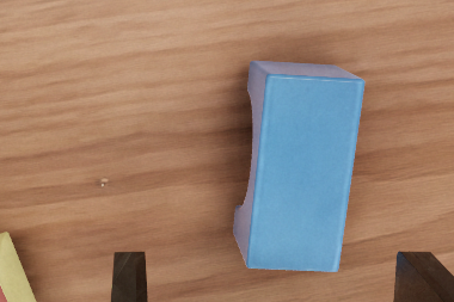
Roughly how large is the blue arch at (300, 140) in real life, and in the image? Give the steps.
Physical size: about 6.3 cm
Edge pixels: (287, 269), (308, 63)
Apparent size = sqrt((308 - 287)^2 + (269 - 63)^2) = 207 px
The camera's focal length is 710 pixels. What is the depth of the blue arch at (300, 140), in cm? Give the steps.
Distance from the camera = focal length * physical size / apparent size = 710 * 6.3 / 207 = 21.6 cm
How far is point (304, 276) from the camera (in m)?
0.250
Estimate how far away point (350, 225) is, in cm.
24.6
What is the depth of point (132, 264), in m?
0.153
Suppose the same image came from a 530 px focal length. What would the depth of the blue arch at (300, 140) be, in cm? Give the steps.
Distance from the camera = focal length * physical size / apparent size = 530 * 6.3 / 207 = 16.1 cm
